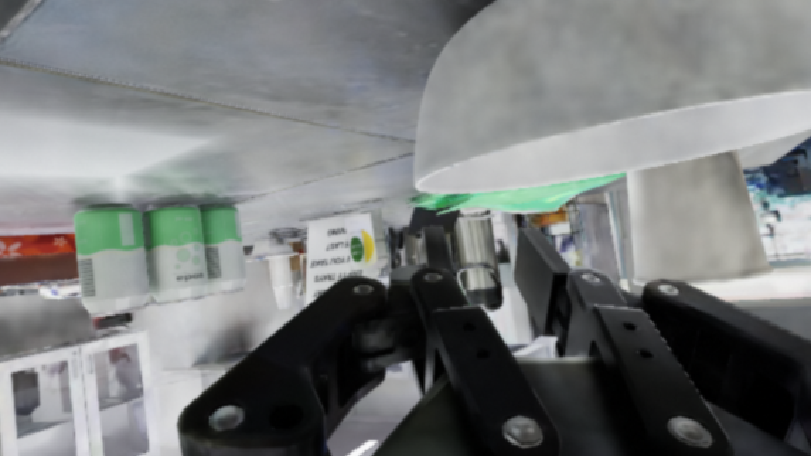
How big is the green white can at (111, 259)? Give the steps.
True size ≈ 12.1 cm
Edges: (105, 204), (117, 314)
Size in pixels = √((117 - 105)² + (314 - 204)²) = 111 px
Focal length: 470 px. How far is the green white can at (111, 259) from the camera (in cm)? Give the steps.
Depth = focal length · true size / size in pixels = 470 · 12.1 / 111 = 51.2 cm
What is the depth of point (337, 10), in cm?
18.2
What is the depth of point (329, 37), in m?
0.204
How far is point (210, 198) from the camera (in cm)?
59.5
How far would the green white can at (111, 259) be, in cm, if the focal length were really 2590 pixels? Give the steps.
Depth = focal length · true size / size in pixels = 2590 · 12.1 / 111 = 282.3 cm
